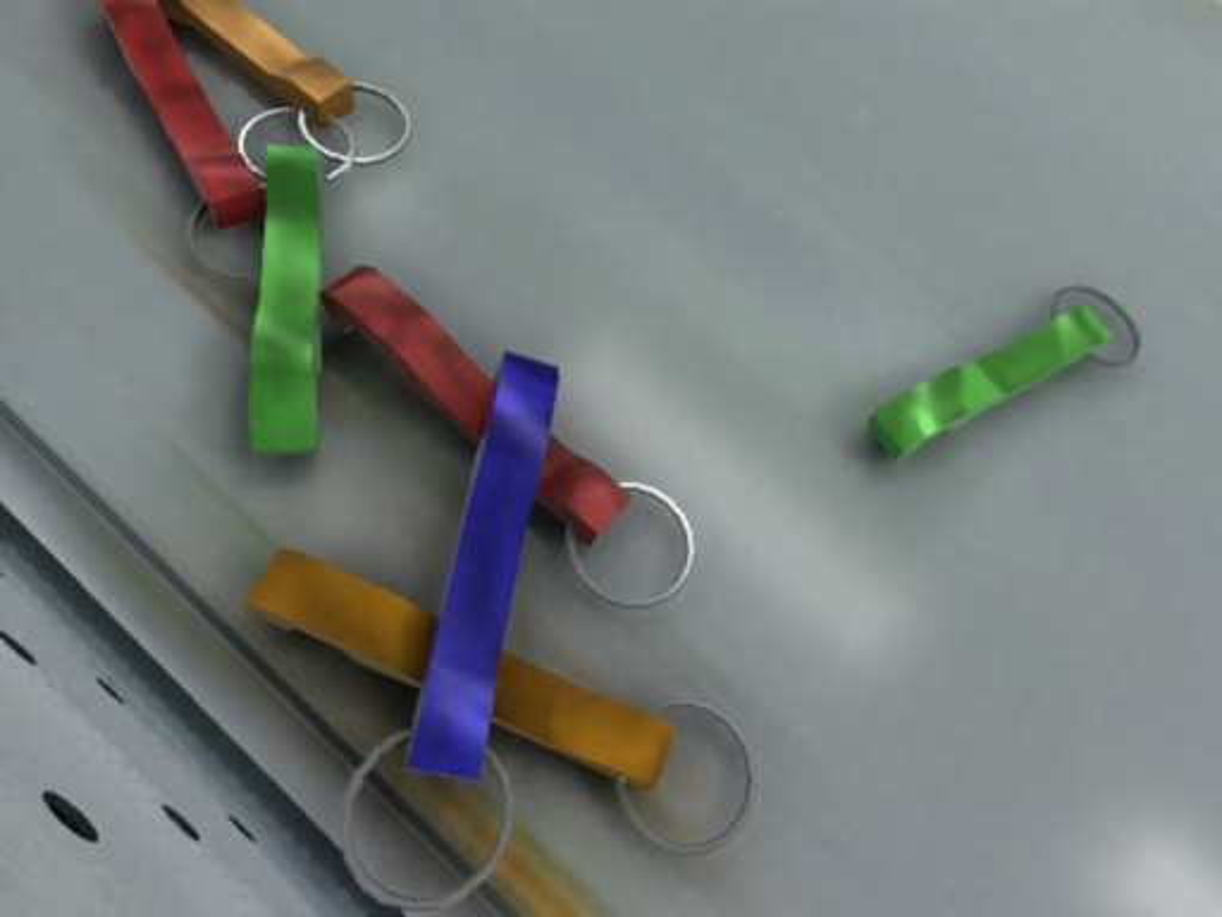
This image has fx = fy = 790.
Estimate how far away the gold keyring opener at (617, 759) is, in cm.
11.4
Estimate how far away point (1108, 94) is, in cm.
21.4
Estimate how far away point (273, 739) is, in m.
0.11
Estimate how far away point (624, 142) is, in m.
0.17
